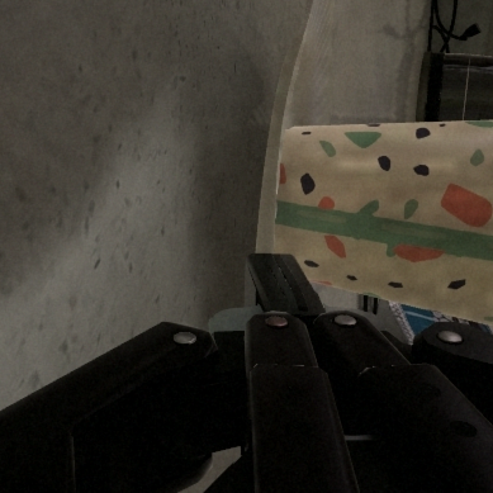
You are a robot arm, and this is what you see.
Side of the patterned paper cup at pixel (356, 224) with respect to the end effector: left or right? Answer: Right
How much more forward travel do the fingers need to be level with the patterned paper cup at pixel (356, 224) in centimetres? A rough figure will do. Answer: Around 6 cm
